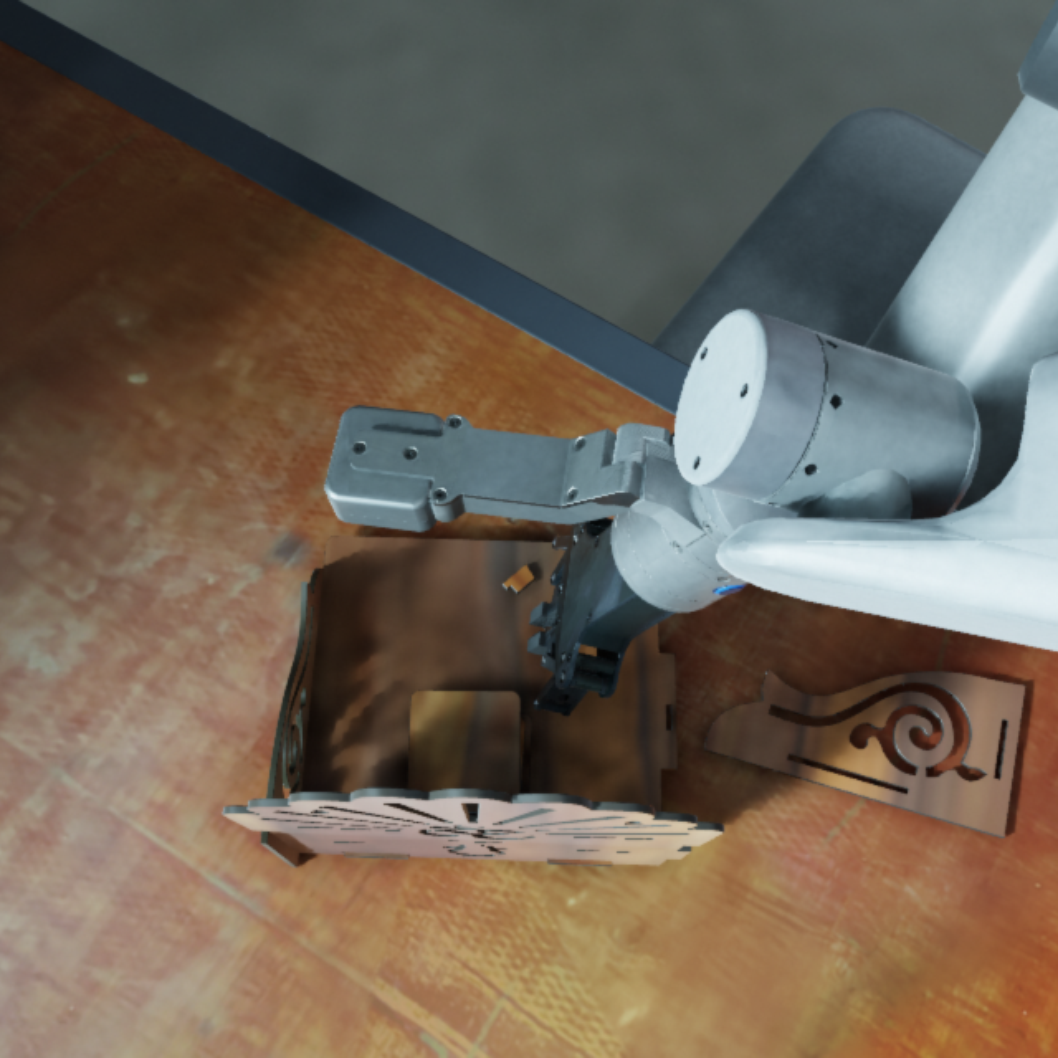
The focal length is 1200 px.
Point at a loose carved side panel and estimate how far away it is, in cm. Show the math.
Pixel: (761, 741)
Opposite edges: (734, 707), (1014, 761)
Size in the image = sqrt((1014 - 734)**2 + (761 - 707)**2) = 285 px
Physical size ~ 14.8 cm
Depth = focal length * physical size / size in the image = 1200 * 14.8 / 285 = 62.3 cm
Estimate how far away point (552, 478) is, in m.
0.453
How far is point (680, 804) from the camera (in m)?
0.621
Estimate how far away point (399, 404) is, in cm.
71.0
